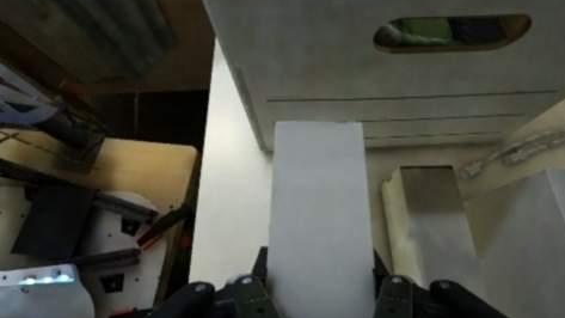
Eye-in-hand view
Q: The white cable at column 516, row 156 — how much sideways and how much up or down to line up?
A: 10.1 in right / 2.0 in up
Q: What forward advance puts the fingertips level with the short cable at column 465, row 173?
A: approx. 6.3 in
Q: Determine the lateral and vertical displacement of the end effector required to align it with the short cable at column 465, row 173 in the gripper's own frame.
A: 7.1 in right / 1.2 in up
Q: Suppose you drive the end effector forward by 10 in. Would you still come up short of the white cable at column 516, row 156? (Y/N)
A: N
